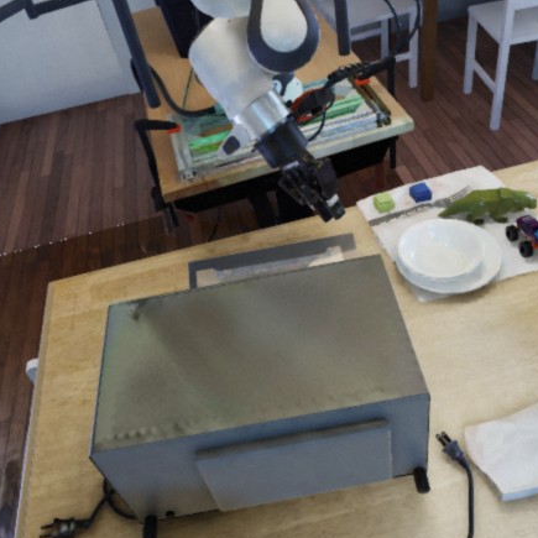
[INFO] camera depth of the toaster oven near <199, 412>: 0.603 m
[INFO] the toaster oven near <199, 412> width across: 0.350 m
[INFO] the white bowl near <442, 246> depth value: 0.983 m
